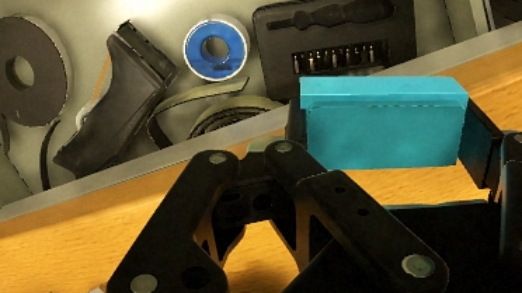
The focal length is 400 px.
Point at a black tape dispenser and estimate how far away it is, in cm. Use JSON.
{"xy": [100, 129], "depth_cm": 32.0}
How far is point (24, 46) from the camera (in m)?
0.315
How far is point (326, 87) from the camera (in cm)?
14.8
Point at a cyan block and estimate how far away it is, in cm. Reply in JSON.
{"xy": [417, 136], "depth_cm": 14.3}
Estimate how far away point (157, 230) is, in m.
0.079
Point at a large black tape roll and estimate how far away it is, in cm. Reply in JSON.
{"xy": [54, 97], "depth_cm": 33.5}
